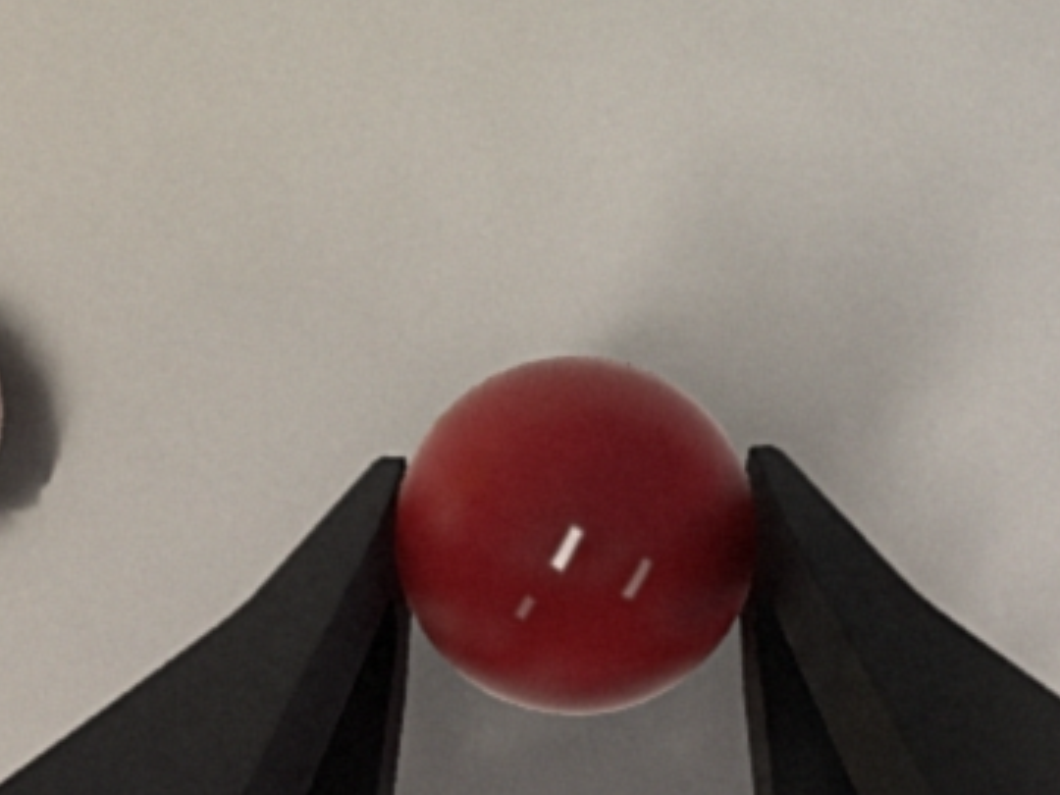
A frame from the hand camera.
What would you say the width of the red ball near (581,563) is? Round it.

The width of the red ball near (581,563) is 3 cm.

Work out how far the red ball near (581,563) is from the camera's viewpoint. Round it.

The red ball near (581,563) lies at roughly 9 cm from the camera.

